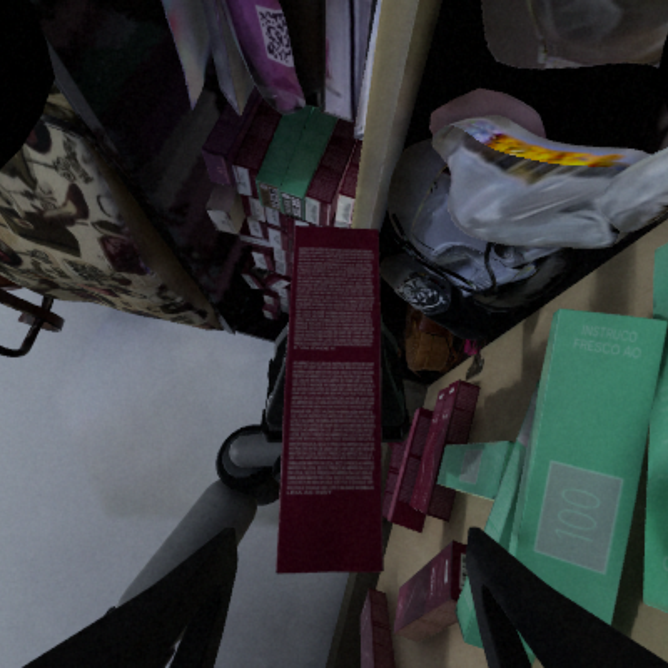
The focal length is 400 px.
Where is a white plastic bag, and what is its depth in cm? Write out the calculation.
Position in the image: (490, 147)
Endpoints: (436, 151), (666, 212)
Apparent size = √((666 - 436)² + (212 - 151)²) = 238 px
Real size ≈ 15.9 cm
Depth = focal length × real size / apparent size = 400 × 15.9 / 238 = 26.7 cm
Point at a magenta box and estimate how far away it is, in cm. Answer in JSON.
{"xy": [461, 406], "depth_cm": 51.4}
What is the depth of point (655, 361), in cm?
18.7
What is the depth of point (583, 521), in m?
0.195
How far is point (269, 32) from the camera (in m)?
0.256
